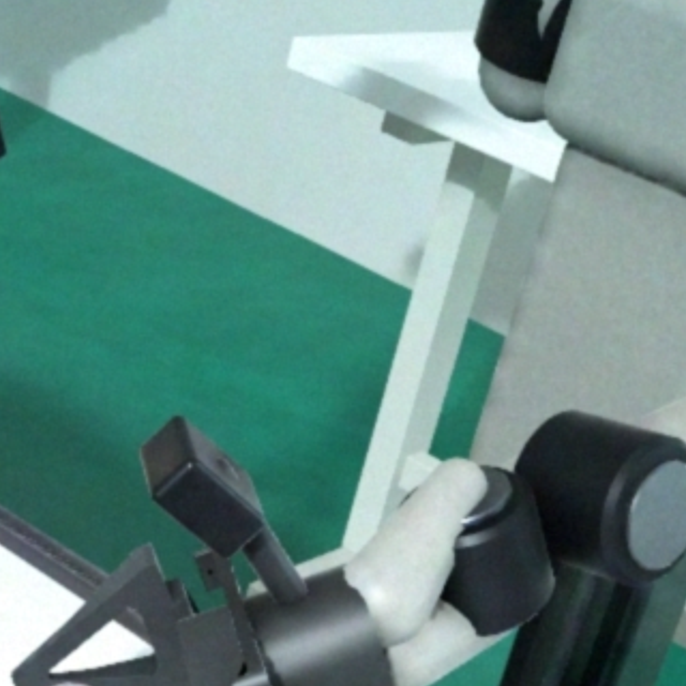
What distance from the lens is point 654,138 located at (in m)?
1.214

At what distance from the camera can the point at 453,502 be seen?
0.705m

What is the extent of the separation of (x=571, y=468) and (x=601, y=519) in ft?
0.089

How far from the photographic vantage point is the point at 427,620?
696 millimetres

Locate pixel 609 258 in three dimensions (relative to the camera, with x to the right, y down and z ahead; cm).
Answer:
(19.0, -6.0, 128.1)

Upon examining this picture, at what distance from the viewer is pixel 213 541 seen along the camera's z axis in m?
0.650

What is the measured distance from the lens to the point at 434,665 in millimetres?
699

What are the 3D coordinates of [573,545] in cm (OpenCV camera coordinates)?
(9.4, 8.2, 72.4)

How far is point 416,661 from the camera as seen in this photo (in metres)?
0.694

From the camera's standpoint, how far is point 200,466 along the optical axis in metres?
0.638

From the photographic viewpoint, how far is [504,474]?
735 millimetres

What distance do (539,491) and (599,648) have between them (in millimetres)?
772

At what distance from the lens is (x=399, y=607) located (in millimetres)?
683

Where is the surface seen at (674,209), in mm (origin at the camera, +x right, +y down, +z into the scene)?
(228, -92, 1246)
